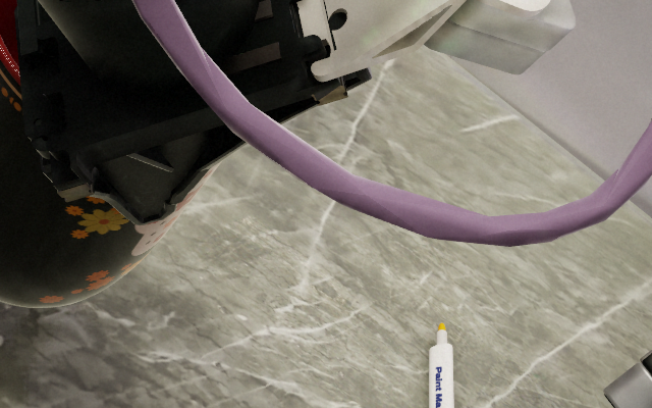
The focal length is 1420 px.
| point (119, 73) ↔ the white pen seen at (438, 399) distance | 35.6 cm |
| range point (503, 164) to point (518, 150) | 2.6 cm |
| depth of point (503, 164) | 90.9 cm |
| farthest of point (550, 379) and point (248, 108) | point (550, 379) |
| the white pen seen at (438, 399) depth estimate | 70.6 cm |
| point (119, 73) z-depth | 39.5 cm |
